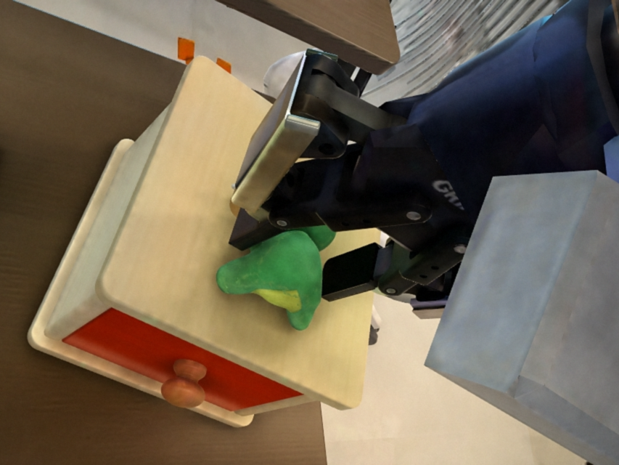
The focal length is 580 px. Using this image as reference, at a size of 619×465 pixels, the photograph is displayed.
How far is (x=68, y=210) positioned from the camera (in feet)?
1.146

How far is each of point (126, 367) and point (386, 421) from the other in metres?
1.218

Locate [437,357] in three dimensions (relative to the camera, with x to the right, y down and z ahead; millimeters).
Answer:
(21, 20, 95)

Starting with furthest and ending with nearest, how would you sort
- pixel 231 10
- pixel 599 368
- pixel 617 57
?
1. pixel 231 10
2. pixel 617 57
3. pixel 599 368

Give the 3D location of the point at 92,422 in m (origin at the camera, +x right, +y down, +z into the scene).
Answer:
(-0.120, 0.105, 0.315)

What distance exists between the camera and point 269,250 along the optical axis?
0.860 ft

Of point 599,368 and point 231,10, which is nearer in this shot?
point 599,368

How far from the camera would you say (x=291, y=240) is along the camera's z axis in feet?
0.873

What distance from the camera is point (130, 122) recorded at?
0.402 metres

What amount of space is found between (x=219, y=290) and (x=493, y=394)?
0.190 m

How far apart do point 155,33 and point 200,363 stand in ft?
4.135

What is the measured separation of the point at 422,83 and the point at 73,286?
1.992 ft

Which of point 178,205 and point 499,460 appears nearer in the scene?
point 178,205

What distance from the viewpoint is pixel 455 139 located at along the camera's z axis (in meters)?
0.165

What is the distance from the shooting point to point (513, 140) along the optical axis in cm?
15.0

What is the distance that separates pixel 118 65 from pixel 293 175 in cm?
24.5

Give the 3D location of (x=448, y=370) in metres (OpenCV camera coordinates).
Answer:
(0.022, 0.022, 0.092)

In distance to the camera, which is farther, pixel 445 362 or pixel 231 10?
pixel 231 10

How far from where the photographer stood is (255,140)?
0.214 m

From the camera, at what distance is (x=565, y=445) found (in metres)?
0.112

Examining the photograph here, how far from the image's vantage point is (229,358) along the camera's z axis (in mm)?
266

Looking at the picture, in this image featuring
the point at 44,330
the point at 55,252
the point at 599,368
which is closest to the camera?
the point at 599,368

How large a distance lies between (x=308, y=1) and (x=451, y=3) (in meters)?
0.463
